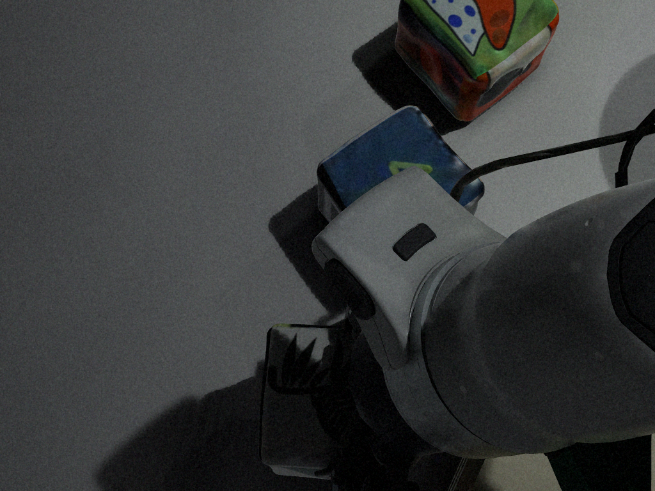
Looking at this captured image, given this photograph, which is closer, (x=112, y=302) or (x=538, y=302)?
(x=538, y=302)

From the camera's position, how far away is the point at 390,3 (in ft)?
2.696

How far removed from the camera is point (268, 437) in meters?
0.620

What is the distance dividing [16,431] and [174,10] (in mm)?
320

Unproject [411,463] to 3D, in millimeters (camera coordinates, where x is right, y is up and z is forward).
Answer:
(41, -107, 550)

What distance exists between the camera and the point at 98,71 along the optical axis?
807 mm

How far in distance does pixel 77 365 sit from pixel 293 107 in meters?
0.234

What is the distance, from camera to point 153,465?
0.728 metres

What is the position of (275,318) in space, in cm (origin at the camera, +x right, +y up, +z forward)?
(-3.5, -4.9, 75.6)

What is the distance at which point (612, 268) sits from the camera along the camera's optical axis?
13.35 inches

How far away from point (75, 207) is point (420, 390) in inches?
15.79

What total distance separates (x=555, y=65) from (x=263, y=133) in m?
0.216

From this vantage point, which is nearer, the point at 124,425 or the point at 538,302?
the point at 538,302

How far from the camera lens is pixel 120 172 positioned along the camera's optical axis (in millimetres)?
785

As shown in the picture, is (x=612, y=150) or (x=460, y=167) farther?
(x=612, y=150)

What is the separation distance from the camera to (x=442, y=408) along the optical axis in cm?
43.9

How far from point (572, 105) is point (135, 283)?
0.332 metres

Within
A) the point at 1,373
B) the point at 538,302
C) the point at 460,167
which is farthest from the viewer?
the point at 1,373

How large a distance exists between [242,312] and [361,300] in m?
0.297

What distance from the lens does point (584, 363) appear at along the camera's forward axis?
0.351m

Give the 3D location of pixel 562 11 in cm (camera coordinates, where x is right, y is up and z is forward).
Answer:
(17.2, 17.1, 82.0)

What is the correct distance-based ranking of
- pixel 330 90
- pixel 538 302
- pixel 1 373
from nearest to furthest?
pixel 538 302 → pixel 1 373 → pixel 330 90

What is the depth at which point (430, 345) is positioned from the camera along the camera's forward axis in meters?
0.437
